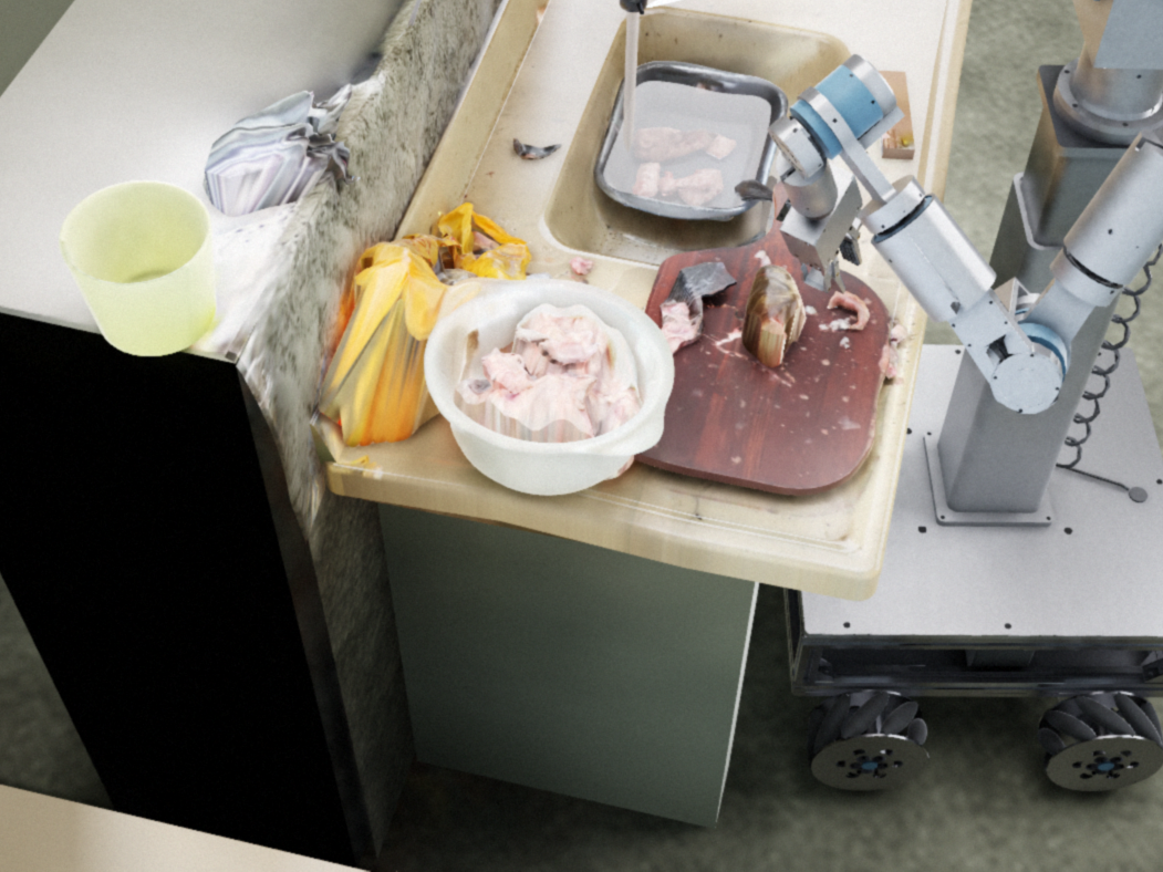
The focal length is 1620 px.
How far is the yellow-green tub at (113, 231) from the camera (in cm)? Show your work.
True span ~ 15.9 cm
Edge pixels: (111, 185), (191, 345)
Apparent span = sqrt((191 - 111)**2 + (345 - 185)**2) = 179 px
Depth = focal length * true span / apparent span = 1620 * 15.9 / 179 = 143.9 cm
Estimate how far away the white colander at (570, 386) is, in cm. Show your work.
True span ~ 24.8 cm
Edge pixels: (427, 384), (671, 388)
Apparent span = sqrt((671 - 427)**2 + (388 - 384)**2) = 244 px
Depth = focal length * true span / apparent span = 1620 * 24.8 / 244 = 164.7 cm
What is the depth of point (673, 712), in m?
2.188
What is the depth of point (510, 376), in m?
1.681
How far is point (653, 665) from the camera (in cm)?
210.7
